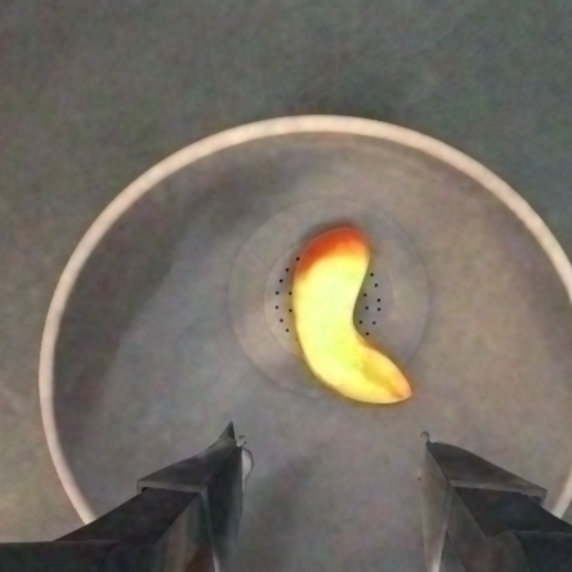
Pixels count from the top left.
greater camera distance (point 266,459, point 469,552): point 266,459
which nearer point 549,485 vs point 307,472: point 549,485
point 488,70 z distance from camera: 0.237 m
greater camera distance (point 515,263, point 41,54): point 41,54
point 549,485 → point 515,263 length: 0.056 m
